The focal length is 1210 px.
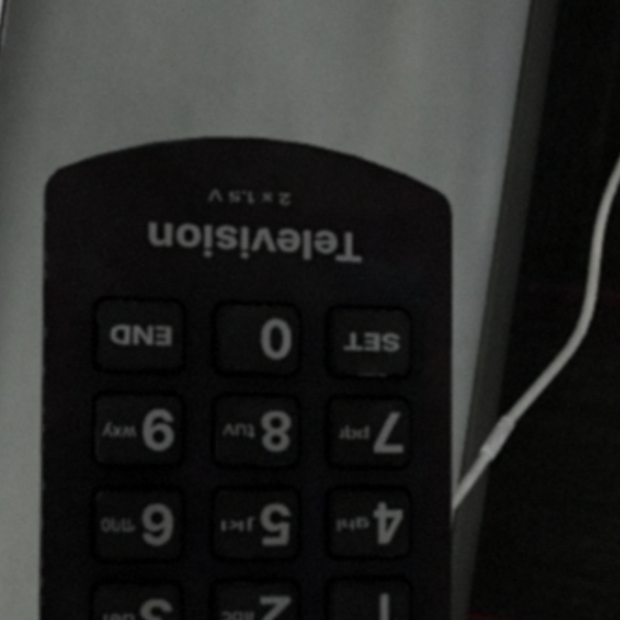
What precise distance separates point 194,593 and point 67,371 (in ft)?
0.098

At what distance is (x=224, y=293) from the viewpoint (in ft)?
0.474

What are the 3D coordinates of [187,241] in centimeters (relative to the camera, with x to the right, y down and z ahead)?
(-1.5, -0.8, 14.4)

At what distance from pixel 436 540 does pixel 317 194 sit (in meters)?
0.045

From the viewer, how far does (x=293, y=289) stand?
147 mm

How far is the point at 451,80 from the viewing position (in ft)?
2.771

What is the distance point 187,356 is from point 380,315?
24 millimetres

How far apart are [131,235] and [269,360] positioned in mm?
22

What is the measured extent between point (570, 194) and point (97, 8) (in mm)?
773

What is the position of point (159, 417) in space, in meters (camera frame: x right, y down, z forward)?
(-0.018, 0.013, 0.139)

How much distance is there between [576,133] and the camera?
1126 mm

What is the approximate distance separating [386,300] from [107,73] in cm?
29.9

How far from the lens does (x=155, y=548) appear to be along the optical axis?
5.41 inches

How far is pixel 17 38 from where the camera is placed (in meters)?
0.375

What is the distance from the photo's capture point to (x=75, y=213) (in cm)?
14.1

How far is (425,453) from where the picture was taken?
14.9cm

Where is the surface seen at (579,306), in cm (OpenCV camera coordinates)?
(24.6, -0.3, 111.2)

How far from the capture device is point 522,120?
1.057 m
